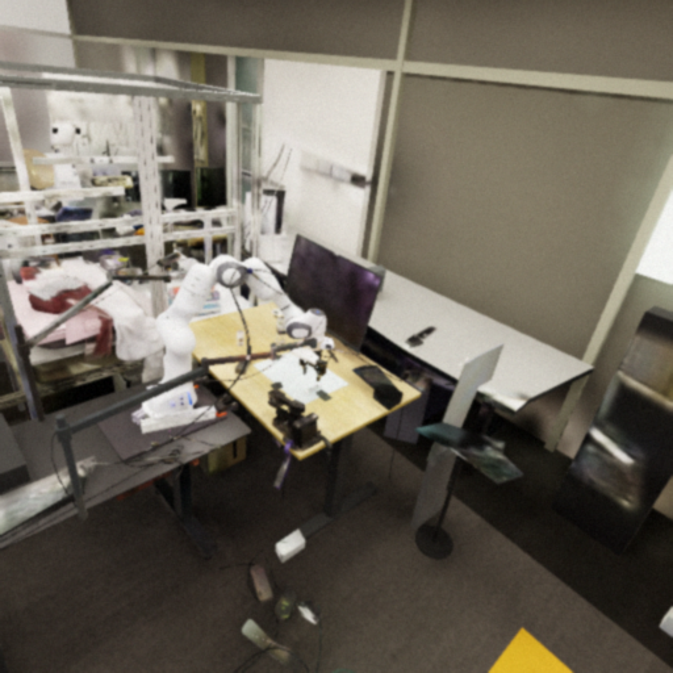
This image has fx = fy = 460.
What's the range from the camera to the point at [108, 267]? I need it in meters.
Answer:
3.00
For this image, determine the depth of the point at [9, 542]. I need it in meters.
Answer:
1.42
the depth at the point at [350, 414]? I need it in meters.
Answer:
2.09
